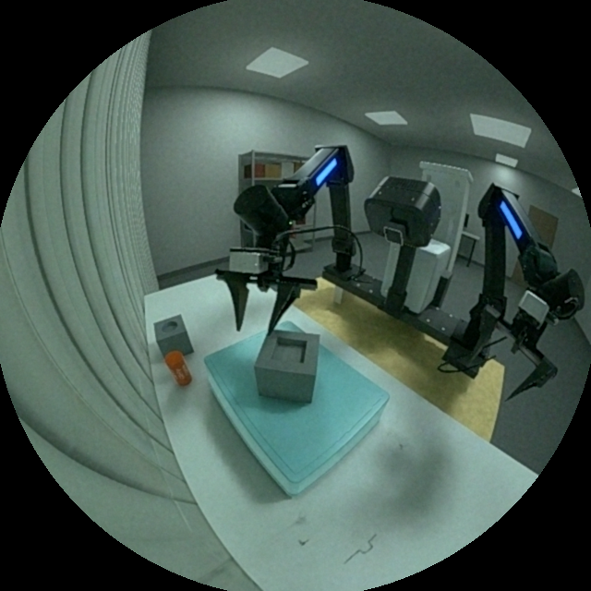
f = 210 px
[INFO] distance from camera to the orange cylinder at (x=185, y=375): 41.7cm.
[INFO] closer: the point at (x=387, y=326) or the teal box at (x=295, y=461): The teal box at (x=295, y=461).
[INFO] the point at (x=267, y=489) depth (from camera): 24.5cm.
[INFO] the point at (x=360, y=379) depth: 35.5cm.
